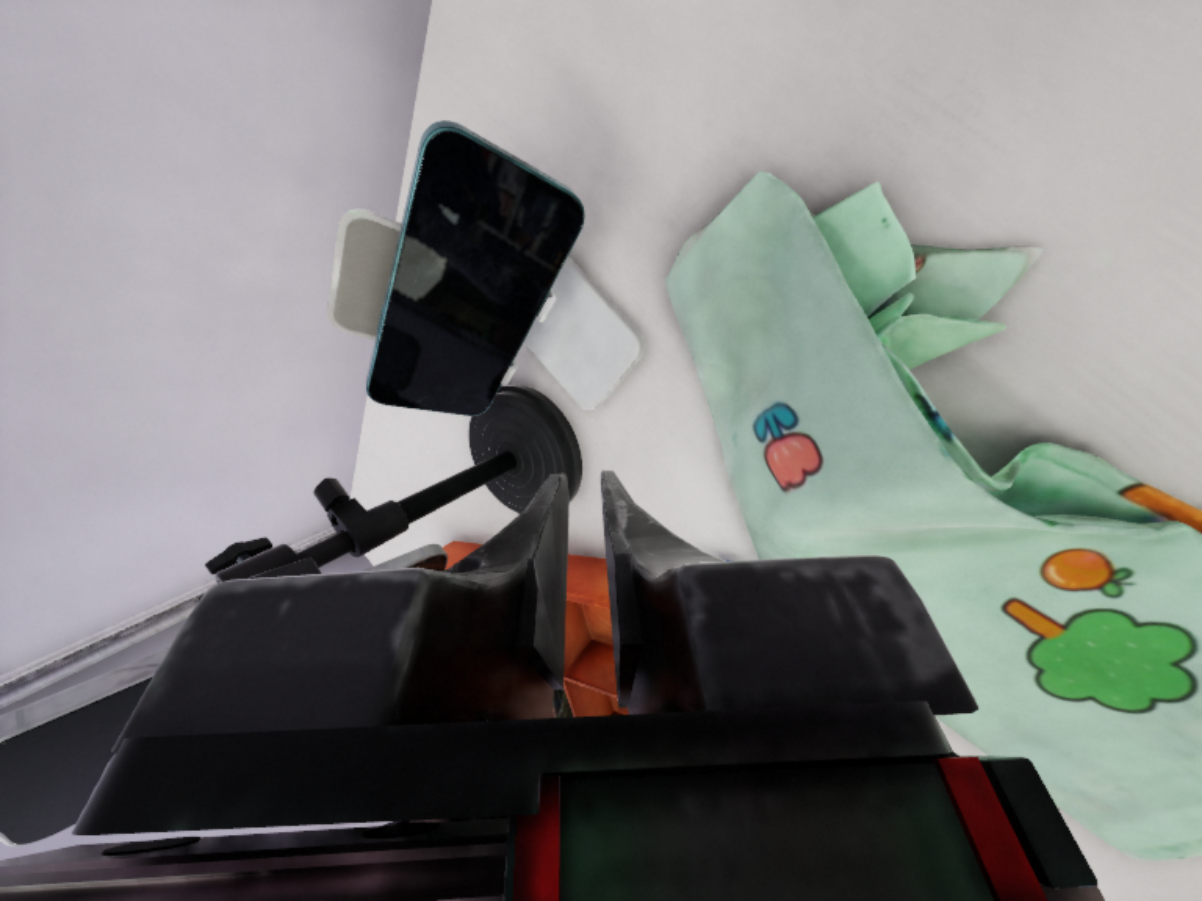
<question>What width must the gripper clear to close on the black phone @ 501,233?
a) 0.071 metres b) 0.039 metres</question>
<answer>a)</answer>
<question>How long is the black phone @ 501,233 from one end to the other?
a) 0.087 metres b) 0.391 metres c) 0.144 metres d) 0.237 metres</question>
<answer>c)</answer>
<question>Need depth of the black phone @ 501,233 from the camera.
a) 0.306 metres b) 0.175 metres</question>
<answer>b)</answer>
